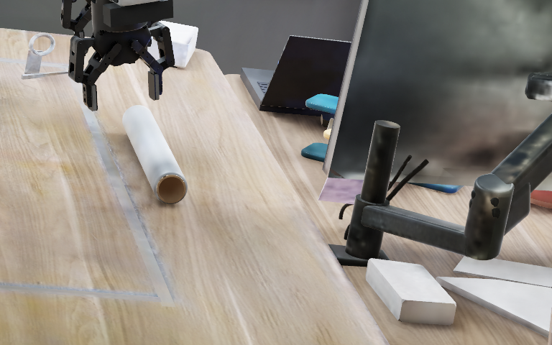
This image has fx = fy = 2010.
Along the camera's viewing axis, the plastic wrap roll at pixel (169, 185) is 2.8 meters out.
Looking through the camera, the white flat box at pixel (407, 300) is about 2.5 meters away.
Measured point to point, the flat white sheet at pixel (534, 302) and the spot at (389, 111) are 0.3 meters apart.
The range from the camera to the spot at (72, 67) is 2.7 meters.
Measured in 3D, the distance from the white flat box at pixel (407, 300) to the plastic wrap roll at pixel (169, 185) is 0.4 meters.
